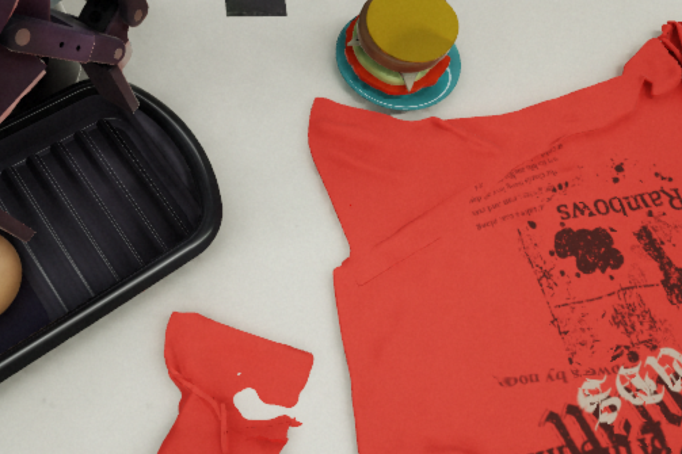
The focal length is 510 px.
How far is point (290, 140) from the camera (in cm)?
38.2
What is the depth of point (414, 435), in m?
0.31
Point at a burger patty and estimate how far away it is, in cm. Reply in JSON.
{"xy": [378, 56], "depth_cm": 36.5}
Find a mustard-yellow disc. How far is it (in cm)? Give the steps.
Position in the image: (425, 38)
Edge pixels: (370, 3), (452, 44)
Apparent size = sqrt((452 - 370)**2 + (44 - 3)**2) = 92 px
Actual size ~ 6.6 cm
Distance = focal length * actual size / apparent size = 510 * 6.6 / 92 = 36.6 cm
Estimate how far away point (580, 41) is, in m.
0.45
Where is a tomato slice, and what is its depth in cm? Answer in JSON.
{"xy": [349, 53], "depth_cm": 39.0}
